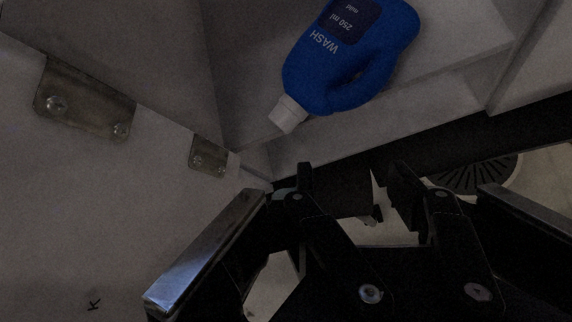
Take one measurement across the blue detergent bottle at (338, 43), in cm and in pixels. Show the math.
Physical span: about 7.2 cm
Edge pixels: (312, 22), (387, 81)
Apparent span = sqrt((387 - 312)^2 + (81 - 22)^2) = 95 px
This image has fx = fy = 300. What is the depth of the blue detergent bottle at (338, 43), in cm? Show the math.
Distance from the camera = focal length * physical span / apparent span = 300 * 7.2 / 95 = 22.7 cm
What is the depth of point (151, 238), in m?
0.181
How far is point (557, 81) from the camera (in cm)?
26.5
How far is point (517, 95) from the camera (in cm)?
27.3
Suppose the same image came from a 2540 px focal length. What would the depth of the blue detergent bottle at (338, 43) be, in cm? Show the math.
Distance from the camera = focal length * physical span / apparent span = 2540 * 7.2 / 95 = 192.5 cm
